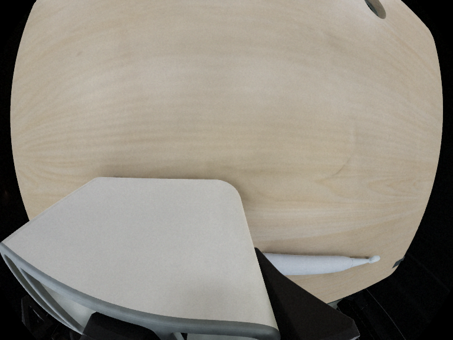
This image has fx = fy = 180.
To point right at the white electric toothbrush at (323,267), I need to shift 11.9 cm right and 8.3 cm down.
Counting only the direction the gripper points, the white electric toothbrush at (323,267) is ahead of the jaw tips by 4.2 cm.
